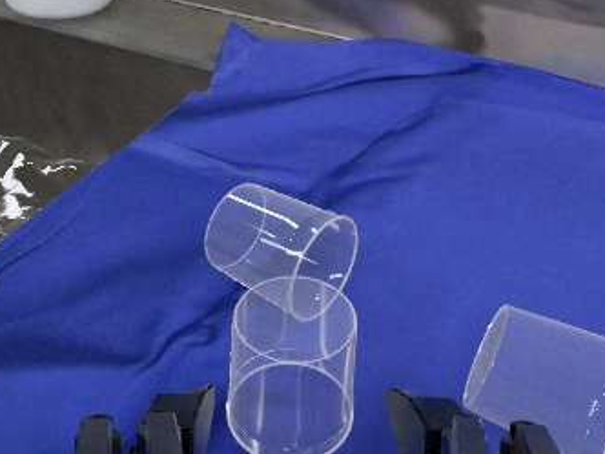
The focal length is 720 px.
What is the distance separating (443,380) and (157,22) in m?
0.41

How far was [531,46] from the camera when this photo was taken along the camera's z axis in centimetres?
51.5

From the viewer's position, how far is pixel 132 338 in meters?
0.31

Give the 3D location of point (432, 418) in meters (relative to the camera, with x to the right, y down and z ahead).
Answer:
(0.033, 0.048, 0.178)

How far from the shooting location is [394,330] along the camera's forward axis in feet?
1.05

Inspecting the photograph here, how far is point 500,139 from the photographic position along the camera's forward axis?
0.46m

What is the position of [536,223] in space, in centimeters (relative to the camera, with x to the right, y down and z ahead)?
(12.6, -0.2, 38.9)

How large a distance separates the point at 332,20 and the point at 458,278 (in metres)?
0.29

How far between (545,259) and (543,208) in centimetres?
4.5

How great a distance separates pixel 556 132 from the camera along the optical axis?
468 millimetres

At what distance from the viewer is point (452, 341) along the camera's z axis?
0.32 metres

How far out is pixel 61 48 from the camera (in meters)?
0.57

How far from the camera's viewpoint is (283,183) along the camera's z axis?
408mm

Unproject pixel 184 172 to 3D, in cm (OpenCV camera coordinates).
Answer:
(-6.7, -3.1, 41.2)

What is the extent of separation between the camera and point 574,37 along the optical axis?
1.639 ft
